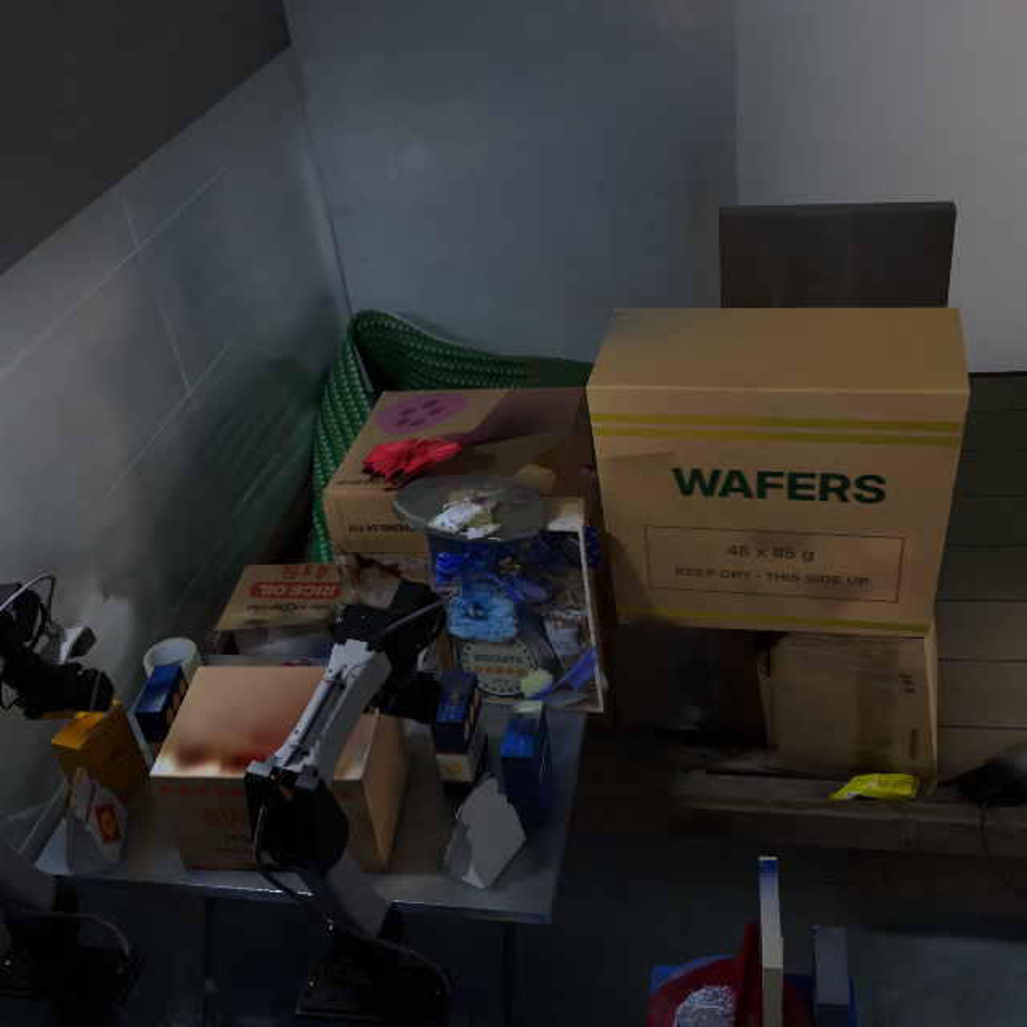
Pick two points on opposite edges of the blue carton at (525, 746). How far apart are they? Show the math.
Physical span ≈ 18.5 cm
Endpoints: (525, 701), (525, 824)
Span in the image = 824 − 701 = 123 px
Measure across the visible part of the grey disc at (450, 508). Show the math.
Physical span ≈ 25.3 cm
Endpoints: (391, 508), (548, 508)
Span in the image = 548 − 391 = 157 px
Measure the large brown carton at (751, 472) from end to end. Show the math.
Physical span ≈ 48.9 cm
Endpoints: (598, 472), (955, 472)
Span in the image = 955 − 598 = 357 px
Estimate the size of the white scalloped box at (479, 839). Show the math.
Physical span ≈ 13.3 cm
Endpoints: (452, 876), (507, 803)
Span in the image = √((507 − 452)² + (876 − 803)²) = 91 px
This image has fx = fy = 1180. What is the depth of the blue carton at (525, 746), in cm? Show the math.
Distance from the camera = focal length × physical span ÷ span in the image = 1180 × 18.5 ÷ 123 = 177.5 cm
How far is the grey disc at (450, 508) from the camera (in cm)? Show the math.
Distance from the camera = focal length × physical span ÷ span in the image = 1180 × 25.3 ÷ 157 = 190.2 cm
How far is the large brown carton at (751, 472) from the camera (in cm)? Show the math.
Distance from the camera = focal length × physical span ÷ span in the image = 1180 × 48.9 ÷ 357 = 161.6 cm
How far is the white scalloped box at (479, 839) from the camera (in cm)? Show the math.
Distance from the camera = focal length × physical span ÷ span in the image = 1180 × 13.3 ÷ 91 = 172.5 cm
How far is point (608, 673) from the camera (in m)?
2.19
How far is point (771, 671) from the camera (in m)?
1.98
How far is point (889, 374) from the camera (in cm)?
155.6
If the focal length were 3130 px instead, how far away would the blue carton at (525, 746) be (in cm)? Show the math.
Distance from the camera = focal length × physical span ÷ span in the image = 3130 × 18.5 ÷ 123 = 470.8 cm
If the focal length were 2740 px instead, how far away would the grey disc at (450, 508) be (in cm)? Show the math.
Distance from the camera = focal length × physical span ÷ span in the image = 2740 × 25.3 ÷ 157 = 441.5 cm
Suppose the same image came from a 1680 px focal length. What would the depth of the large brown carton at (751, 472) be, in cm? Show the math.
Distance from the camera = focal length × physical span ÷ span in the image = 1680 × 48.9 ÷ 357 = 230.1 cm
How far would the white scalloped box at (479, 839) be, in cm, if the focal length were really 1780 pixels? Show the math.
Distance from the camera = focal length × physical span ÷ span in the image = 1780 × 13.3 ÷ 91 = 260.2 cm
